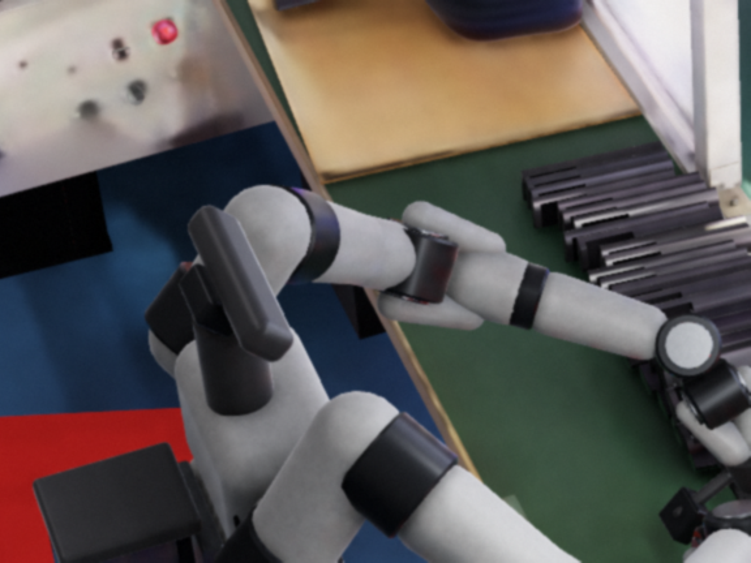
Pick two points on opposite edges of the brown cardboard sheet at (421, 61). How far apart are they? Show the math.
Actual size ≈ 37.8 cm
Endpoints: (284, 92), (581, 27)
Size in pixels = sqrt((581 - 284)^2 + (92 - 27)^2) = 304 px
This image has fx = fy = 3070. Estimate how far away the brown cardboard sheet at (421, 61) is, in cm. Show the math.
Distance from the camera = focal length * actual size / size in pixels = 3070 * 37.8 / 304 = 381.7 cm
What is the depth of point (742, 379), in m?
2.977
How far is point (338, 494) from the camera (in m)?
2.493
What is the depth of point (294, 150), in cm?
371.2
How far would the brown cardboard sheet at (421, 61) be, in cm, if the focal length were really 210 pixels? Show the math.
Distance from the camera = focal length * actual size / size in pixels = 210 * 37.8 / 304 = 26.1 cm
